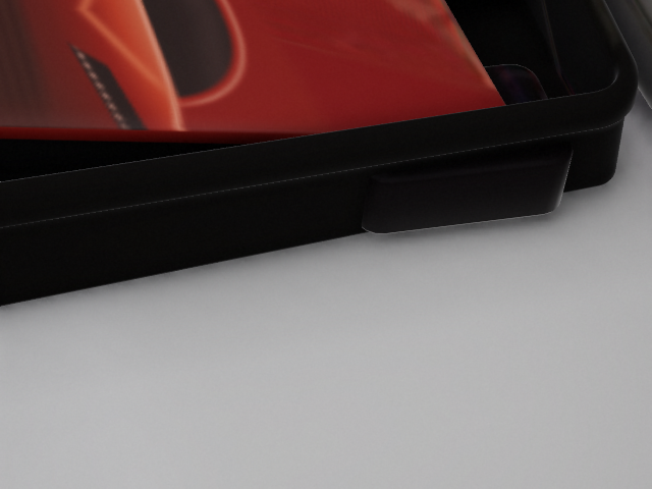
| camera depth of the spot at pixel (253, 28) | 77.5 centimetres. |
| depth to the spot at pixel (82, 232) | 72.4 centimetres. |
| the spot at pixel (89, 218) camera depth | 71.8 centimetres. |
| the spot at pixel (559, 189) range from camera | 77.6 centimetres. |
